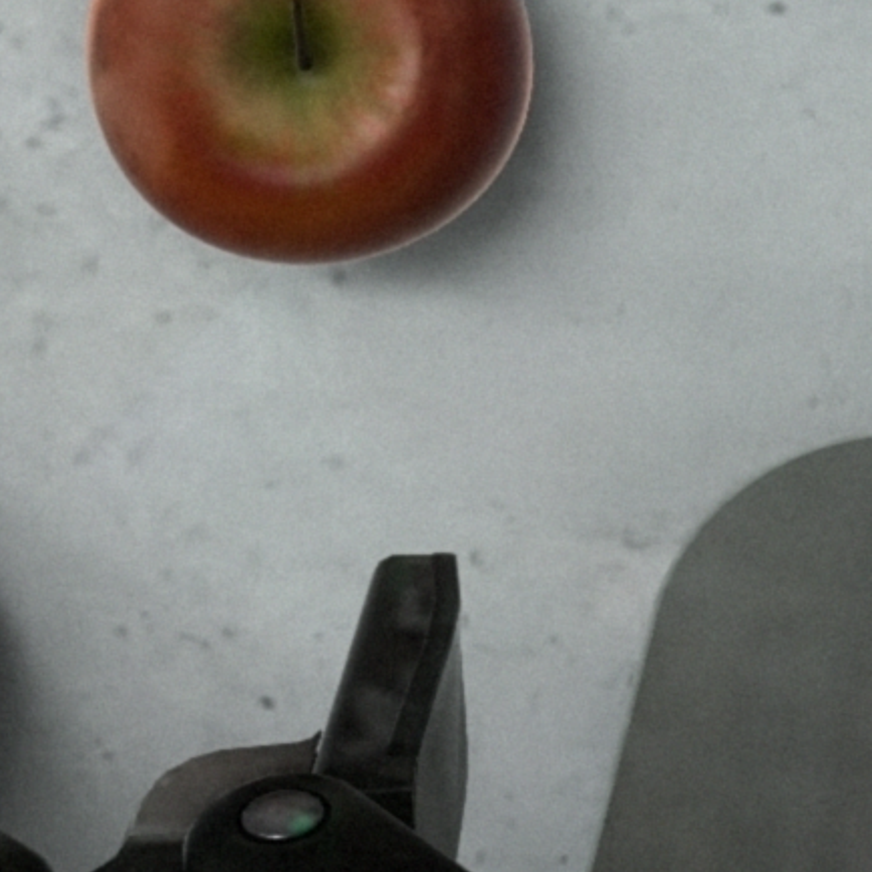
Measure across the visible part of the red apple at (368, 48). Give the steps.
Physical span ≈ 6.2 cm
Edge pixels: (86, 48), (532, 48)
Span in the image = 532 − 86 = 446 px
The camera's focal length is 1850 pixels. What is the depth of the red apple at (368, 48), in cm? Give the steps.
Distance from the camera = focal length × physical span ÷ span in the image = 1850 × 6.2 ÷ 446 = 25.7 cm
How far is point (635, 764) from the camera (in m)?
0.507
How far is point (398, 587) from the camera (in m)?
0.145
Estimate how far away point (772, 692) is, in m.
0.504
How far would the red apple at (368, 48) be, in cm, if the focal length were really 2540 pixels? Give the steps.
Distance from the camera = focal length × physical span ÷ span in the image = 2540 × 6.2 ÷ 446 = 35.3 cm
